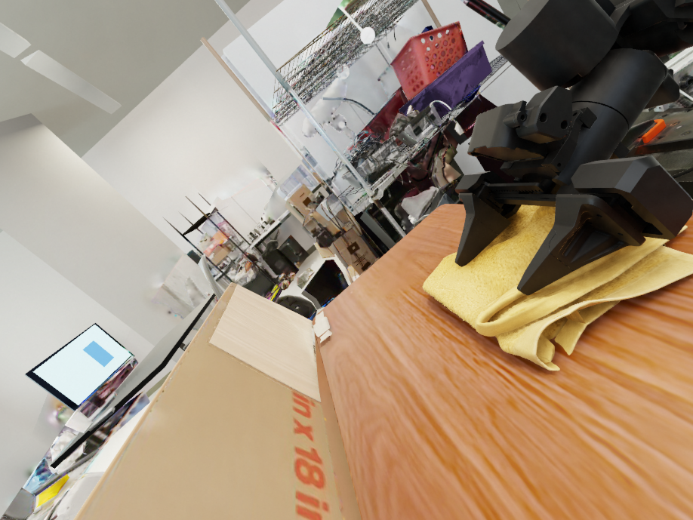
What's the depth to the light wood grain board at <269, 324>? (in centimeters) Leave out the unit.

44.7

Depth comparison between the spot at pixel <520, 450> and the spot at pixel <355, 376>: which is farther?

spot at pixel <355, 376>

In this picture, how far from the camera is the spot at pixel <664, 99>? (in centimeters) Leave out the unit.

25.2

I'd like the distance from the camera to the spot at pixel <629, 112>. (in centimeters) Leave out the unit.

23.3

